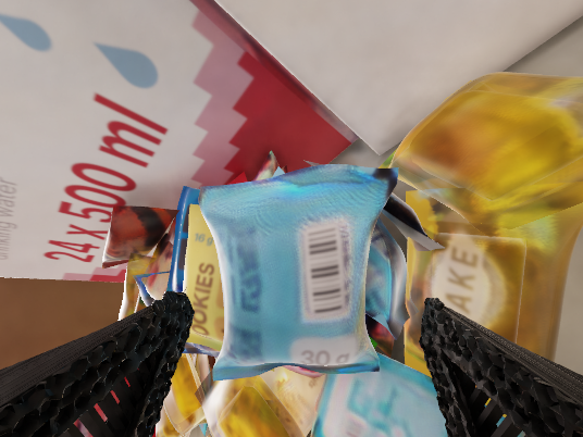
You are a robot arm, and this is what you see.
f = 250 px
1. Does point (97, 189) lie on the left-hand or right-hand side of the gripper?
Left
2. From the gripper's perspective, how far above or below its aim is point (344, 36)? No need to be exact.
10 centimeters up
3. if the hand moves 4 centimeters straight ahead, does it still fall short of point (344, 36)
Yes
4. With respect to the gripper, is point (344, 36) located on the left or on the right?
Right
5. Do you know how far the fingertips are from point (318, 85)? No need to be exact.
12 centimeters
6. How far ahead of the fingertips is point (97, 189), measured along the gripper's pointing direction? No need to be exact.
10 centimeters
